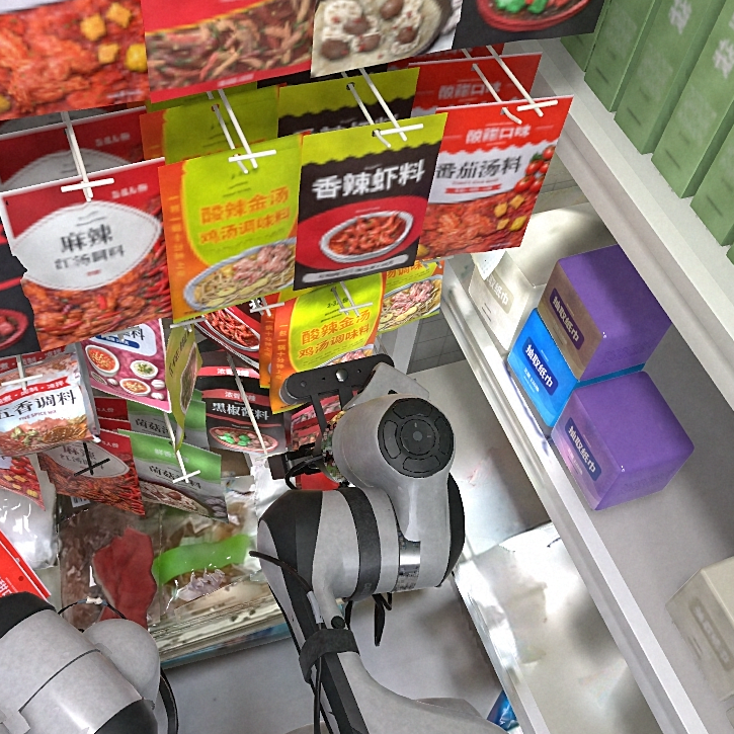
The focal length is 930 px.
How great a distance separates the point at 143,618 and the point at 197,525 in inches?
7.73

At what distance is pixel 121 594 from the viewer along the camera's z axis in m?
1.42

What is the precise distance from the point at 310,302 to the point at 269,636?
2.649ft

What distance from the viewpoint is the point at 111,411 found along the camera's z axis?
1365mm

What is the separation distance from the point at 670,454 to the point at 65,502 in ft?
3.30

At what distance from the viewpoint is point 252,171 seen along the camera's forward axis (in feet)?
2.82

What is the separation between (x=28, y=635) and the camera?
856mm

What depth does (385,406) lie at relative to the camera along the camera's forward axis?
0.80 metres

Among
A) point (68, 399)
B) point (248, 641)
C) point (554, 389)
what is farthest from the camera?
point (248, 641)

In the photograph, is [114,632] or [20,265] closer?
[20,265]

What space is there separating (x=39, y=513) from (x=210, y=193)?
85.4cm

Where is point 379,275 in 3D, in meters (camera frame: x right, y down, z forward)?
(0.015, -0.113, 1.154)

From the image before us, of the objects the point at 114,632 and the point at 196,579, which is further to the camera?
the point at 196,579

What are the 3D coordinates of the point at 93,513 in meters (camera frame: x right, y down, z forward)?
(-0.457, 0.246, 1.542)

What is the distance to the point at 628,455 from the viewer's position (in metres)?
1.14

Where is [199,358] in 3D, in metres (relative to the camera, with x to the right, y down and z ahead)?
(-0.233, -0.011, 1.289)

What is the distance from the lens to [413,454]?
0.78 meters

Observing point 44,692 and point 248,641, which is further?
point 248,641

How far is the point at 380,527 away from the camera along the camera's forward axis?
2.623 ft

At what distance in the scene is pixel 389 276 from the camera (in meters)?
1.29

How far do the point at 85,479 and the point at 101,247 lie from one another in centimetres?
66.4

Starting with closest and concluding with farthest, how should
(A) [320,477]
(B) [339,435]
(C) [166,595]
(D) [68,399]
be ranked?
(B) [339,435]
(D) [68,399]
(A) [320,477]
(C) [166,595]

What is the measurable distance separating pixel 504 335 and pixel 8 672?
31.28 inches
